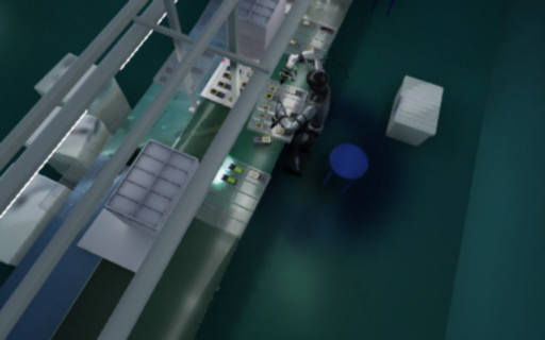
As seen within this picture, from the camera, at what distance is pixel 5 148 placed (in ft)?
3.72

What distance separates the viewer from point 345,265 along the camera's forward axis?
287.7 centimetres

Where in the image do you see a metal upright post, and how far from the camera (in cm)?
[234,28], 164.7 cm

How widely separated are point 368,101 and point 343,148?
1.08 metres

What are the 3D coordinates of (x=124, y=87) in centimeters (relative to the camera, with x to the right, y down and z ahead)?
(-154.6, -85.9, 345.2)

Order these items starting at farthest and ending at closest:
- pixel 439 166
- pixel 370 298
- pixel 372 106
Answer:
1. pixel 372 106
2. pixel 439 166
3. pixel 370 298

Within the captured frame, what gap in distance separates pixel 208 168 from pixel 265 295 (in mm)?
1595

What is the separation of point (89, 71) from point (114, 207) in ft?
4.66

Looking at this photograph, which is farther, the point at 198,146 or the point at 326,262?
the point at 326,262

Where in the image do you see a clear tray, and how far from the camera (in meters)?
[221, 196], 2.262 meters

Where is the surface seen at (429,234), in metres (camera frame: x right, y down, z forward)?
(1.443, 0.592, 3.048)

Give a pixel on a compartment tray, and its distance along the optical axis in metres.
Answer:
[167,176], 1.957 metres

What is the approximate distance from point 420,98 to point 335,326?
229.5 cm

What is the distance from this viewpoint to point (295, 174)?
317.7 cm

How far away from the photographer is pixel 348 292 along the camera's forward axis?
278.6 cm

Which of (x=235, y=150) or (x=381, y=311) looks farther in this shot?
(x=381, y=311)

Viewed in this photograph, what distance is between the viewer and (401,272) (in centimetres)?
288.7

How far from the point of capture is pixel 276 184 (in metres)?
3.14

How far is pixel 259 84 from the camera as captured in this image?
69.49 inches

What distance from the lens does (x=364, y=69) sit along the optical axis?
3.79 metres
